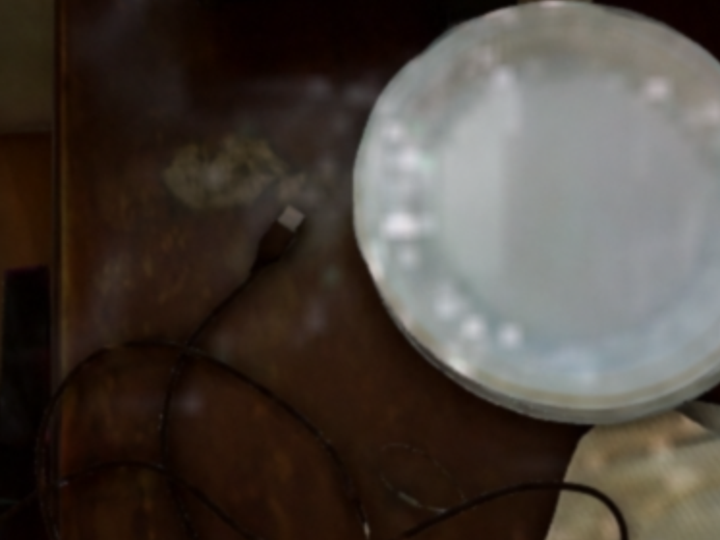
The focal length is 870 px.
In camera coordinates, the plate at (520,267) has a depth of 518 millimeters.
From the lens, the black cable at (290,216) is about 540 millimeters away.
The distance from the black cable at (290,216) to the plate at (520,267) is 143 millimeters.
